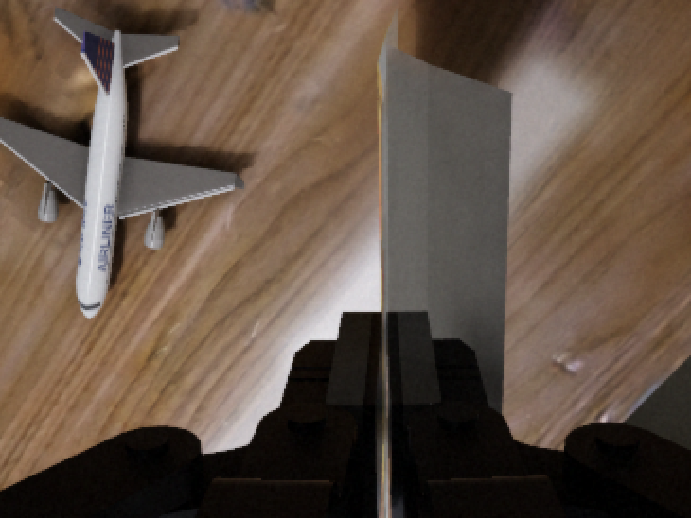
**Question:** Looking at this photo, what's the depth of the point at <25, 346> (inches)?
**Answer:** 19.8 inches.

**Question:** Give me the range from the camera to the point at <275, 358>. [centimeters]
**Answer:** 48.0 centimeters.

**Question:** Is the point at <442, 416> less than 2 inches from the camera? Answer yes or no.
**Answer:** No.

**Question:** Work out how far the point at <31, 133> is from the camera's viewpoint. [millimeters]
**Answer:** 448 millimeters.

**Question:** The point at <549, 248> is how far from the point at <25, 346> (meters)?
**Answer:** 0.277 meters.

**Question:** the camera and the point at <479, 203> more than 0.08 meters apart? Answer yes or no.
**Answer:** Yes.

